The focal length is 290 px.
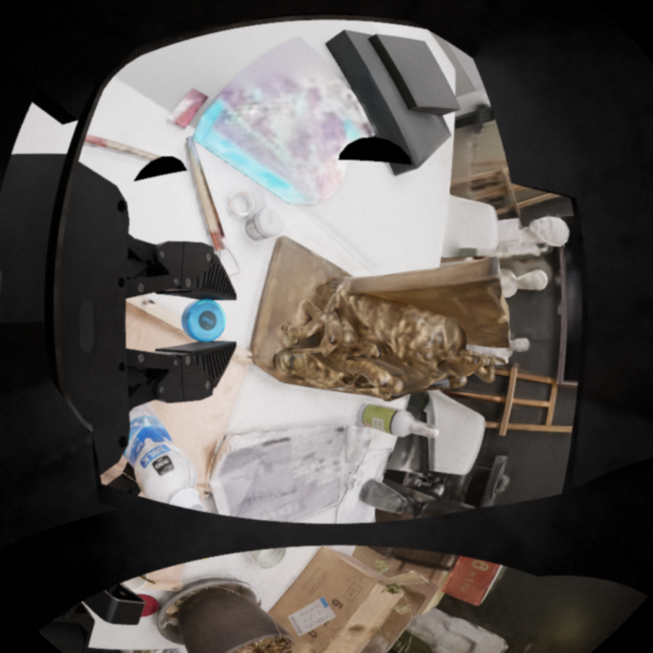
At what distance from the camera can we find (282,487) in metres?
0.57

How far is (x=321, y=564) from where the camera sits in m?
0.63

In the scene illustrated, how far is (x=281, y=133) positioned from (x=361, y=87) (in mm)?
422

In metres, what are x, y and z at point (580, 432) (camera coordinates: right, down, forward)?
(0.015, 0.006, 0.012)

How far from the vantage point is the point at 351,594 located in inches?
20.48

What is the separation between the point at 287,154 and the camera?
1.839ft

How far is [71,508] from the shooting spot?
9mm

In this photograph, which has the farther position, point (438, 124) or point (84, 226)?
point (438, 124)

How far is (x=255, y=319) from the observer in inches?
21.33

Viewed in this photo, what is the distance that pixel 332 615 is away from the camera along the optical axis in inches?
19.07

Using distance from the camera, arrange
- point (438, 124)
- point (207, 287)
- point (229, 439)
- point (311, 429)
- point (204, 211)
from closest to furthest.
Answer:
point (207, 287)
point (204, 211)
point (229, 439)
point (311, 429)
point (438, 124)

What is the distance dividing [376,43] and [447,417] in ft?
6.09

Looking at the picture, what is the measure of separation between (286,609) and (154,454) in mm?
753

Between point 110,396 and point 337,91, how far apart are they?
0.93 meters

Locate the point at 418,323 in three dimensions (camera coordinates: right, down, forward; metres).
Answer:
(0.181, -0.006, 0.550)

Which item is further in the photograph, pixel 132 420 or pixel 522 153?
pixel 132 420

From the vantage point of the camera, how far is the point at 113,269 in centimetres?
6.4
